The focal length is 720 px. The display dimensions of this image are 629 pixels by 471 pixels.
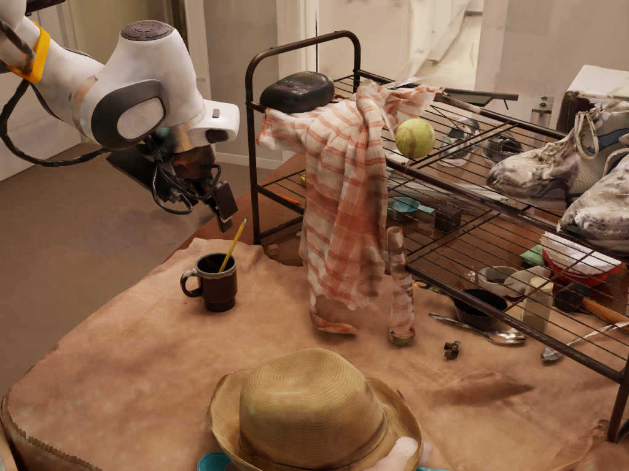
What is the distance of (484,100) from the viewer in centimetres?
151.3

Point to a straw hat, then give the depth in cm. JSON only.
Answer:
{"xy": [268, 430], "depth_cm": 92.8}

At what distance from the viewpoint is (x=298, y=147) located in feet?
4.215

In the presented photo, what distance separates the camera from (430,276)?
1.152 metres

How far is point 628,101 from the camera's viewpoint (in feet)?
5.661

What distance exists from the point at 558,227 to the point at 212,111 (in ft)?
1.654

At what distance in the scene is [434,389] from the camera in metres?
1.108

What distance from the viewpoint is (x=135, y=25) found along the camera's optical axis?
0.944 m

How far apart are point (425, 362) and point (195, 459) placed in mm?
410

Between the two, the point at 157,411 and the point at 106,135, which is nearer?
the point at 106,135

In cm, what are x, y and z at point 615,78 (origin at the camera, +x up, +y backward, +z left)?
(40.6, -184.9, -77.6)

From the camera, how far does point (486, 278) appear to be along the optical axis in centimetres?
140.1

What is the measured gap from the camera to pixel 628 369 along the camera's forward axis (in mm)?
923

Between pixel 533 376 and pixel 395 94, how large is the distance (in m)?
0.510

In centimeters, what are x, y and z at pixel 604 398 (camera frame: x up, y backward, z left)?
(-25.5, -111.6, -45.2)

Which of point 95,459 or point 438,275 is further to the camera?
point 438,275

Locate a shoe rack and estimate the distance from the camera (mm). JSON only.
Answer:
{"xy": [596, 365], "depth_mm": 960}

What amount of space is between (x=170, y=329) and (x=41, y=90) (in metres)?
0.489
